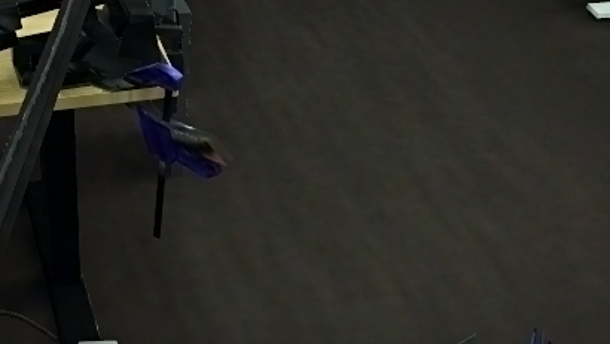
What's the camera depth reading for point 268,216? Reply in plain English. Point 268,216 sits about 2.41 m away.
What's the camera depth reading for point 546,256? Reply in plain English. Point 546,256 sits about 2.41 m away.
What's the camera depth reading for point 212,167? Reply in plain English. Point 212,167 sits about 1.43 m away.
